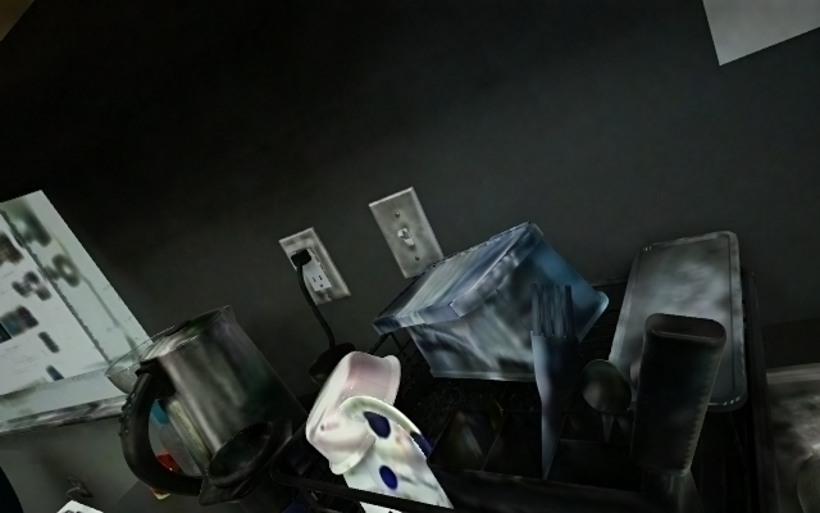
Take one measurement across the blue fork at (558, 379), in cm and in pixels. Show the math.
Physical size ≈ 2.7 cm
Edge pixels: (536, 381), (579, 378)
Size in pixels = √((579 − 536)² + (381 − 378)²) = 43 px
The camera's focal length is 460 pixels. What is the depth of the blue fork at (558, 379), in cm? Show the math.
Distance from the camera = focal length × physical size / size in pixels = 460 × 2.7 / 43 = 28.9 cm
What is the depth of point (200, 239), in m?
0.73
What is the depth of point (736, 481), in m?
0.34
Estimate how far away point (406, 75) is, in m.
0.50
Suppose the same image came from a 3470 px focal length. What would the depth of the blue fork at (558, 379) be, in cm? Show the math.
Distance from the camera = focal length × physical size / size in pixels = 3470 × 2.7 / 43 = 217.9 cm
